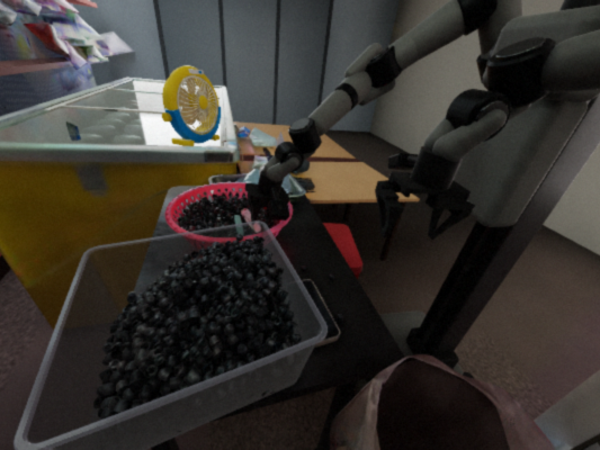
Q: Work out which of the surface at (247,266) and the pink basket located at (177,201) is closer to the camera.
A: the surface at (247,266)
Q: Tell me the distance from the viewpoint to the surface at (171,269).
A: about 47.7 centimetres
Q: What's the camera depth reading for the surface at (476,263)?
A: about 74.3 centimetres
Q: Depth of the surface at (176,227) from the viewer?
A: about 57.5 centimetres
